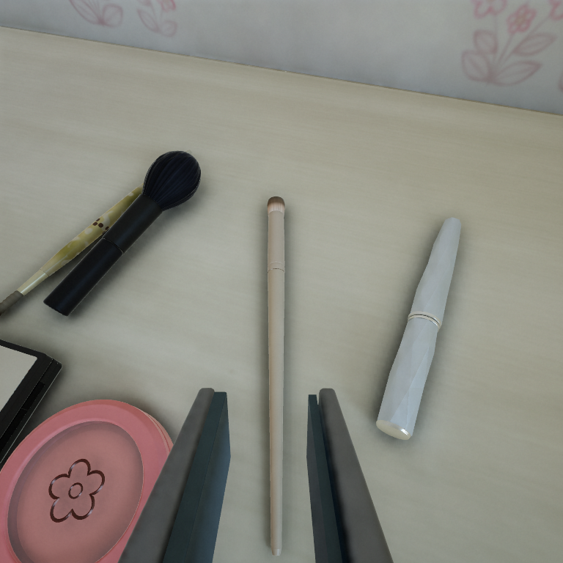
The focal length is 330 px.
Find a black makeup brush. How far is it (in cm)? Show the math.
Location: (168, 193)
Opposite edges: (46, 305), (194, 157)
Size in the image = √((194 − 46)² + (305 − 157)²) = 209 px
Physical size ≈ 10.4 cm
Depth = focal length × physical size ÷ size in the image = 330 × 10.4 ÷ 209 = 16.4 cm
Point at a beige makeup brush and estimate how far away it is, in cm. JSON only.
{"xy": [276, 238], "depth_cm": 17.5}
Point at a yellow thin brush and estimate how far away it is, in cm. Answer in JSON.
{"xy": [87, 234], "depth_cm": 18.0}
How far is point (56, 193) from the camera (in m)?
0.21
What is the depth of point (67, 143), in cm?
23.2
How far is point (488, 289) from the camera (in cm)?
16.8
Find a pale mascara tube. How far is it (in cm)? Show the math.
Location: (411, 377)
Opposite edges: (392, 436), (424, 315)
Size in the image = √((424 − 392)² + (436 − 315)²) = 125 px
Physical size ≈ 5.2 cm
Depth = focal length × physical size ÷ size in the image = 330 × 5.2 ÷ 125 = 13.7 cm
